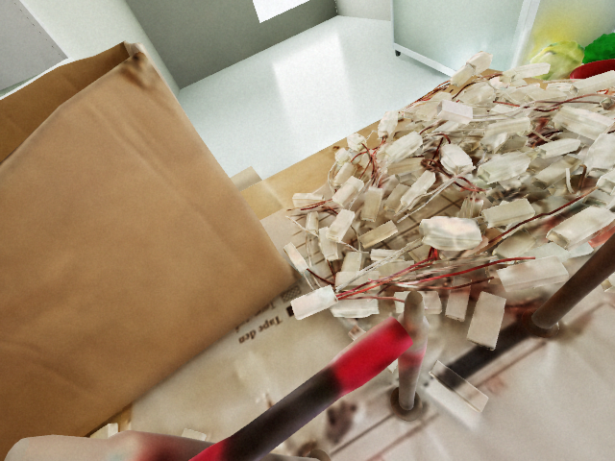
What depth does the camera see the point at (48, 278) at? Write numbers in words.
one hundred twenty-five millimetres
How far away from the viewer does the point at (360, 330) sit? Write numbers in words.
one hundred fifty-six millimetres
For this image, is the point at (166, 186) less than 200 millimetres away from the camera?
yes
